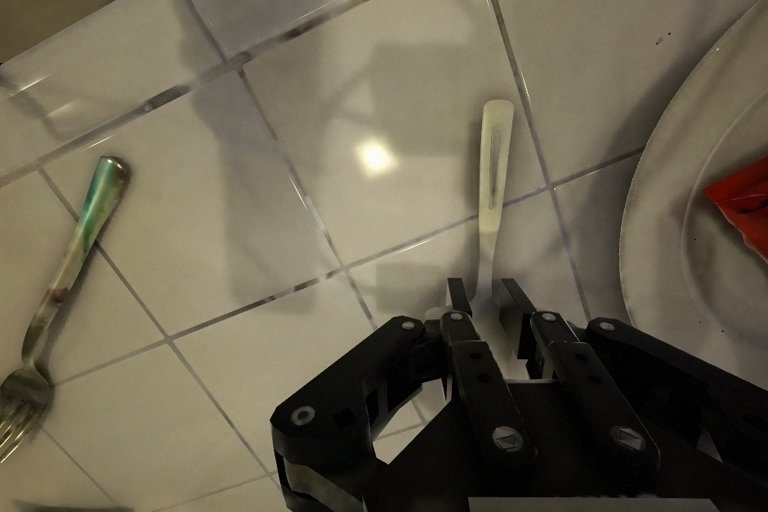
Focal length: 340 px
How far away from the viewer does the metal utensil at (98, 211) sit? Tell me briefly. About 163 millimeters from the camera.
Looking at the image, how far left or right of the fingertips is the metal utensil at (98, 211)? Tell me briefly. About 187 millimeters left.
To aim straight at the metal utensil at (98, 211), how far up or down in the tool frame should the gripper travel? Tell me briefly. Should be 42 millimeters up.
